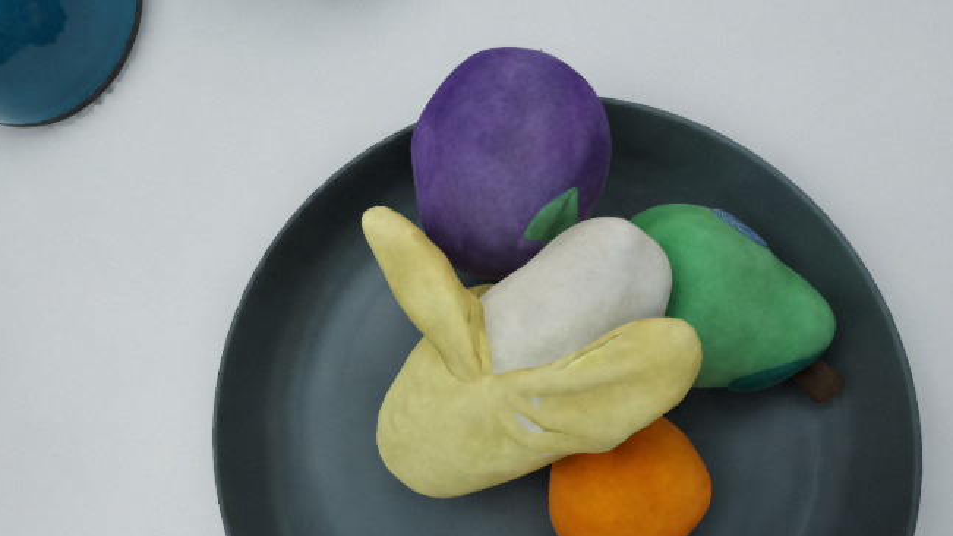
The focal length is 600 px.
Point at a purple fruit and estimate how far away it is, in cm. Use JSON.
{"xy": [527, 175], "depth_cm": 17.4}
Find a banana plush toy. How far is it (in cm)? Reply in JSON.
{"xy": [574, 385], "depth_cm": 15.9}
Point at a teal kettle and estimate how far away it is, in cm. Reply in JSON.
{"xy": [63, 3], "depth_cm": 26.8}
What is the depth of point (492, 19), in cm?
26.9
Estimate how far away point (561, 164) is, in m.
0.174
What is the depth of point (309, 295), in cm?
26.1
